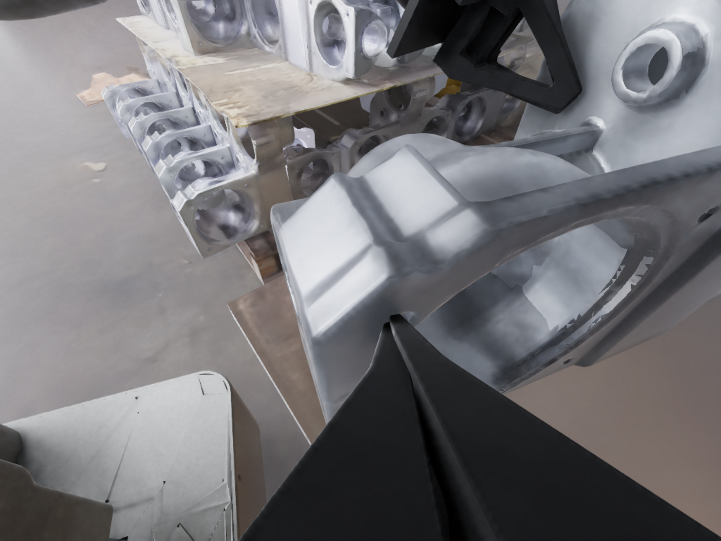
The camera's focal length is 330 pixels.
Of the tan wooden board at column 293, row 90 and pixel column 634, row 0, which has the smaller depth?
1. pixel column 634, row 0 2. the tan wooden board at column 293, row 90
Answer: 1. pixel column 634, row 0
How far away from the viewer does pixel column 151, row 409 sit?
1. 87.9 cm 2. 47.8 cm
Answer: 2. 47.8 cm
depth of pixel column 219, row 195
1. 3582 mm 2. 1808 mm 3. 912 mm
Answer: 3. 912 mm
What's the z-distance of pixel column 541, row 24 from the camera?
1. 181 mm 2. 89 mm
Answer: 1. 181 mm
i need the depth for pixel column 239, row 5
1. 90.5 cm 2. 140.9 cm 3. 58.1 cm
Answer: 1. 90.5 cm
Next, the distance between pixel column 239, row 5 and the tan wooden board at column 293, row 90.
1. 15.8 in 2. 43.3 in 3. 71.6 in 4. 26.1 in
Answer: 1. 15.8 in
